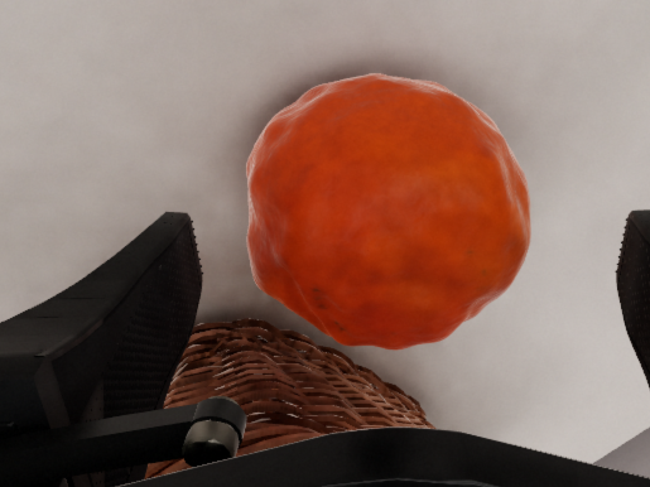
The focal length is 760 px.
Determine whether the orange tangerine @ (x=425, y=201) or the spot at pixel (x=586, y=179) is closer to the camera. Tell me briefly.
That's the orange tangerine @ (x=425, y=201).
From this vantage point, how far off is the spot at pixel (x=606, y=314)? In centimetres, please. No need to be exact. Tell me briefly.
It's about 32 cm away.
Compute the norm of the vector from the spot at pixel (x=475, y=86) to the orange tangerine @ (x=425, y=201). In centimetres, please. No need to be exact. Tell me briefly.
7 cm
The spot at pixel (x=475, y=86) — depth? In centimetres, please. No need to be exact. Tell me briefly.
Close to 22 cm.
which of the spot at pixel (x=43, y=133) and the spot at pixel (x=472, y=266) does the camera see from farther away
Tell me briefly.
That's the spot at pixel (x=43, y=133).
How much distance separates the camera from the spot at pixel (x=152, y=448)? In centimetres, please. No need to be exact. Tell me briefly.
Around 11 cm.
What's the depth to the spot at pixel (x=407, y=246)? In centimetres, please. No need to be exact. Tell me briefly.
It's about 17 cm away.
